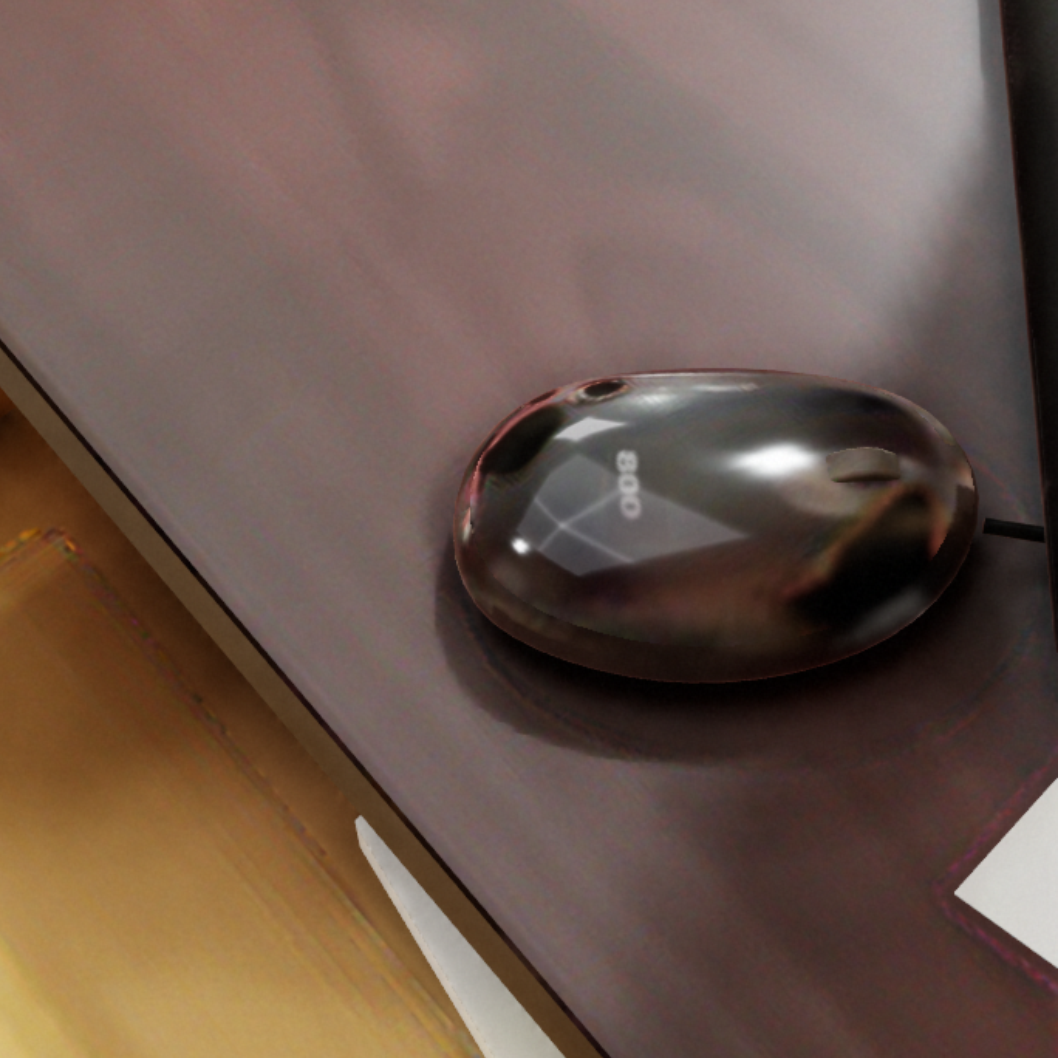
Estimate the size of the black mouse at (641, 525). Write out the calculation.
Real span ≈ 9.2 cm
Edges: (453, 525), (977, 525)
Span in the image = 977 - 453 = 524 px
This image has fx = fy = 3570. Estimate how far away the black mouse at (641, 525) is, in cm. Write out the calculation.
Depth = focal length * real span / span in the image = 3570 * 9.2 / 524 = 62.7 cm
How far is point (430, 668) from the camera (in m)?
0.653
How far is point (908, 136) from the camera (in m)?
0.683
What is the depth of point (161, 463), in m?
0.679
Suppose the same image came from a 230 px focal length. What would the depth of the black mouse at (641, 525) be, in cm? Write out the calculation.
Depth = focal length * real span / span in the image = 230 * 9.2 / 524 = 4.0 cm
